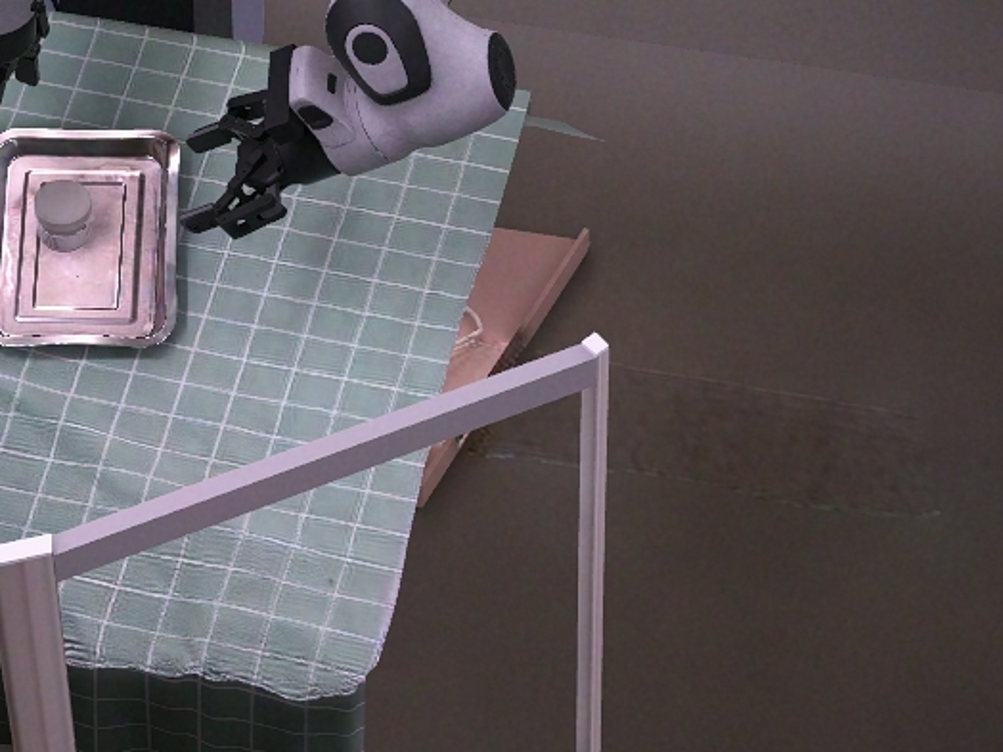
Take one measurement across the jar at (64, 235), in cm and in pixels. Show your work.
True size: about 4.6 cm
Endpoints: (40, 239), (89, 232)
Size in pixels = sqrt((89 - 40)^2 + (239 - 232)^2) = 49 px
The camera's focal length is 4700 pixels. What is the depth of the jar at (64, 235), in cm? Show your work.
Distance = focal length * true size / size in pixels = 4700 * 4.6 / 49 = 441.2 cm
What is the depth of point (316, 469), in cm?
335.8
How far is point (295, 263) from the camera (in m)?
4.362
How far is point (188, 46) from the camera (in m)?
4.515
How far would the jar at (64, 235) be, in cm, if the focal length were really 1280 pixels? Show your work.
Distance = focal length * true size / size in pixels = 1280 * 4.6 / 49 = 120.2 cm
